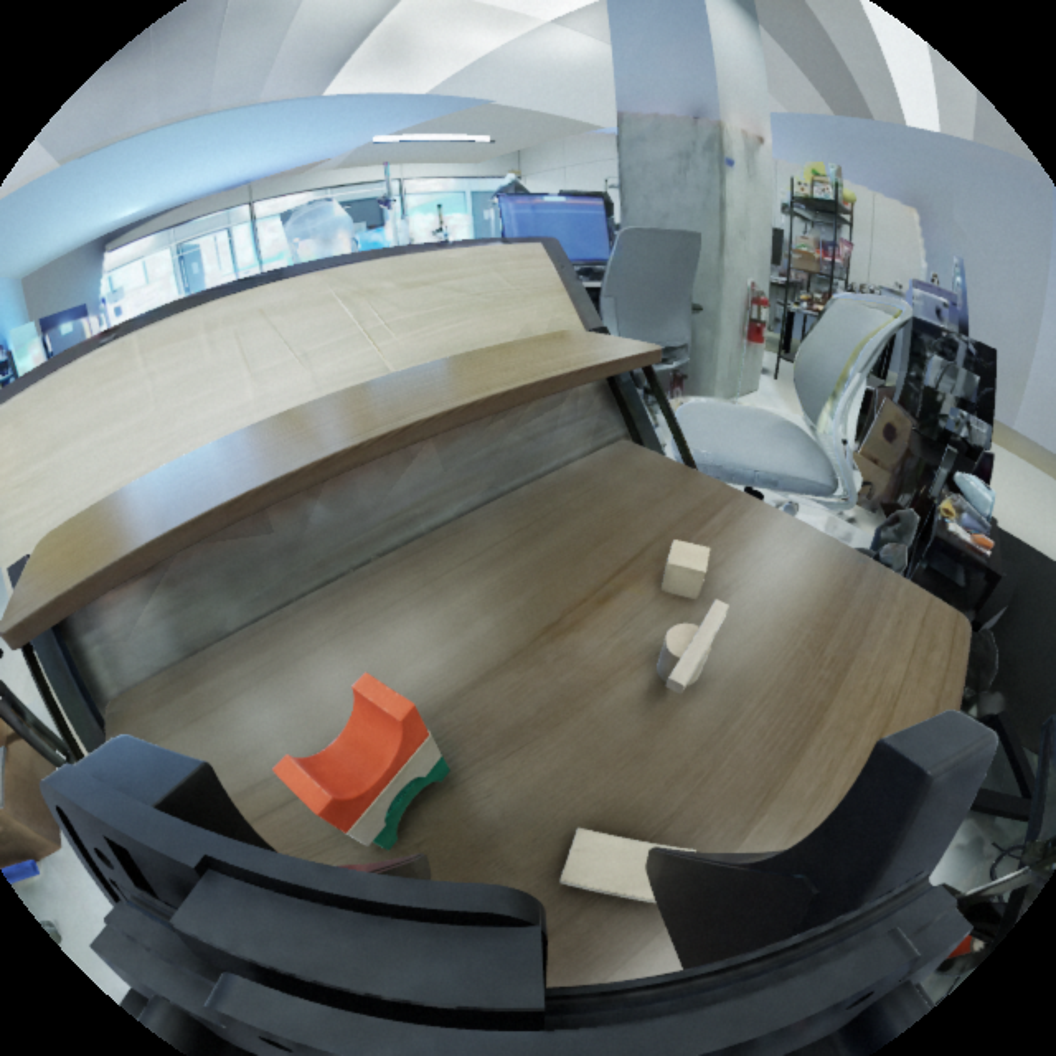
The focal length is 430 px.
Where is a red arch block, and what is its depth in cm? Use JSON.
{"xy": [375, 725], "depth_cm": 16.0}
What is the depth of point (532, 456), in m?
0.459
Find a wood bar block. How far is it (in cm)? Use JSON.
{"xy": [713, 619], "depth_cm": 24.0}
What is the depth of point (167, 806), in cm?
2.8
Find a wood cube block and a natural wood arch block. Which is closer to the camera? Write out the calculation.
Wood cube block: at (695, 561), depth ≈ 29.8 cm
Natural wood arch block: at (419, 766), depth ≈ 17.5 cm
Comparison: 17.5 < 29.8
Closer to the camera: natural wood arch block
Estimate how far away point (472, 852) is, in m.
0.176
